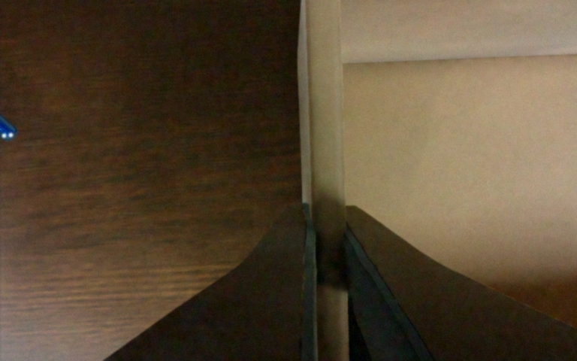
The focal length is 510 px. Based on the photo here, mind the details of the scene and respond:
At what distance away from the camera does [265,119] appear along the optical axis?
0.17 meters

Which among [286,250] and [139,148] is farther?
[139,148]

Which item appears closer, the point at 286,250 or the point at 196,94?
the point at 286,250

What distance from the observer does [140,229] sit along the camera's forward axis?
0.582 ft

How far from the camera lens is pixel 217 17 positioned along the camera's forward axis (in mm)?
171

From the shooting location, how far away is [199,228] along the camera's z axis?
0.583 ft

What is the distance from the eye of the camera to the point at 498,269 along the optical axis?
0.17 metres

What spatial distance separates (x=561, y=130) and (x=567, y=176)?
0.051 feet

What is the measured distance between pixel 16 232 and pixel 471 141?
158 mm

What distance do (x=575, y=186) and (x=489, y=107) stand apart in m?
0.04

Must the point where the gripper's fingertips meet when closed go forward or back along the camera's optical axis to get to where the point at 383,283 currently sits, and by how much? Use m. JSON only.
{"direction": "back", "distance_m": 0.045}

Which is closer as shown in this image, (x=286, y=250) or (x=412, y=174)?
(x=286, y=250)

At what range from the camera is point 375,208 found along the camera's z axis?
0.17 m

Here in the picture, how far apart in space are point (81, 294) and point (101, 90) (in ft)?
0.23

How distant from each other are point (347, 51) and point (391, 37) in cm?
1.9

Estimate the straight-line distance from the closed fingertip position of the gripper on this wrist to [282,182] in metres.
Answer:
0.08

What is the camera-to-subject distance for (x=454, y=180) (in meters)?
0.17

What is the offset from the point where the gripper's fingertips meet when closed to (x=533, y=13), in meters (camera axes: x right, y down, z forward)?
(0.048, -0.048, 0.017)

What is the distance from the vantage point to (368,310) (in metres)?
0.06

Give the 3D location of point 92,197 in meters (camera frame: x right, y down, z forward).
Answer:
(-0.067, 0.006, 0.176)

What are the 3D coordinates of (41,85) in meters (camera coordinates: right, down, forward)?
(-0.082, -0.032, 0.172)

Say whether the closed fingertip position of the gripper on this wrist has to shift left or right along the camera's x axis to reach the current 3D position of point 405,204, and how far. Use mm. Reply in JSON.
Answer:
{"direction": "right", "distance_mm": 33}

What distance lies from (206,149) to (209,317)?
5.27 inches

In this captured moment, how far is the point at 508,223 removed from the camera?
6.86 inches

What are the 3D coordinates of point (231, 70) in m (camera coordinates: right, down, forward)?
(-0.019, -0.037, 0.172)
